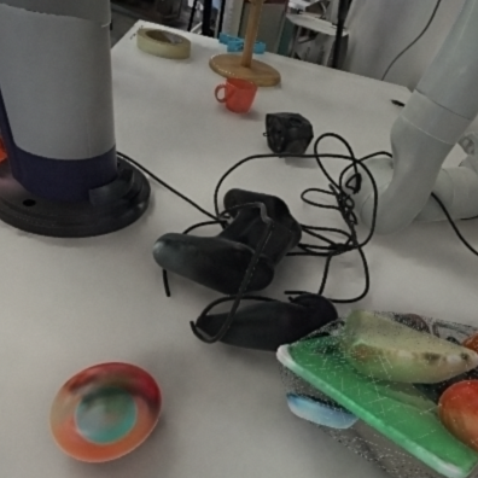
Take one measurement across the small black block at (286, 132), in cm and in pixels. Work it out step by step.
Real span ≈ 7.4 cm
Opposite edges: (265, 131), (313, 134)
Span in the image = √((313 - 265)² + (134 - 131)²) = 48 px
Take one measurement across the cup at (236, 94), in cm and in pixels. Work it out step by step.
Real span ≈ 6.8 cm
Opposite edges: (215, 88), (253, 100)
Span in the image = √((253 - 215)² + (100 - 88)²) = 40 px
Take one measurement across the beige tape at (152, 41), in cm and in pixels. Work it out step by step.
Real span ≈ 11.3 cm
Opposite edges: (136, 38), (190, 49)
Span in the image = √((190 - 136)² + (49 - 38)²) = 55 px
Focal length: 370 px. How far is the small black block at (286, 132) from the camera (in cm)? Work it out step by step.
Distance = focal length · real span / span in the image = 370 · 7.4 / 48 = 57.0 cm
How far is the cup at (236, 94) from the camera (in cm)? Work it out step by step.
Distance = focal length · real span / span in the image = 370 · 6.8 / 40 = 62.9 cm
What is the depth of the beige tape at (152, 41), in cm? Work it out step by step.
Distance = focal length · real span / span in the image = 370 · 11.3 / 55 = 76.0 cm
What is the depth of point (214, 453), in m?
0.244
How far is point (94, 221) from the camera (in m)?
0.352
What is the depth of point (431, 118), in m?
0.380
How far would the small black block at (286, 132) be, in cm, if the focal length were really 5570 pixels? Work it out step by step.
Distance = focal length · real span / span in the image = 5570 · 7.4 / 48 = 858.7 cm
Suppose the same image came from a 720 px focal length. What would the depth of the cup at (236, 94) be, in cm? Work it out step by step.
Distance = focal length · real span / span in the image = 720 · 6.8 / 40 = 122.4 cm
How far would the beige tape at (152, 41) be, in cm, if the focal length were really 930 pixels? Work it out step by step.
Distance = focal length · real span / span in the image = 930 · 11.3 / 55 = 191.1 cm
